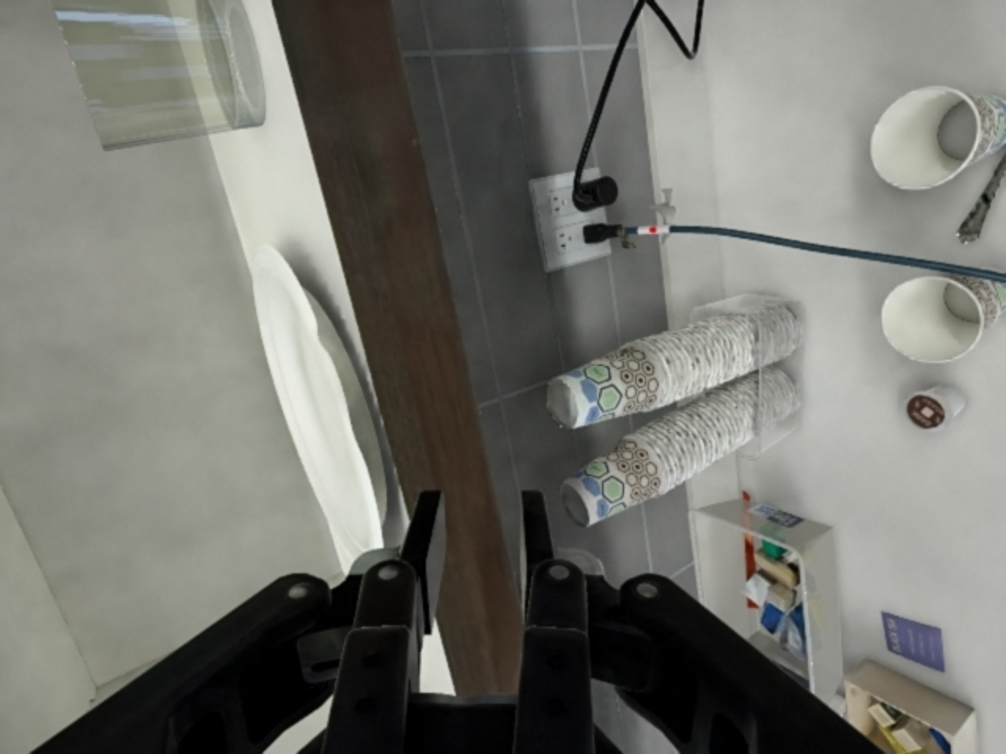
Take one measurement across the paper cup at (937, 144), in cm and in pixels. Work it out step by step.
Physical span ≈ 8.5 cm
Edge pixels: (937, 86), (937, 184)
Span in pixels = 184 - 86 = 98 px
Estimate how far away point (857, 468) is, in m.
0.798
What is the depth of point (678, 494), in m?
0.938
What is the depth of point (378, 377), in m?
0.302
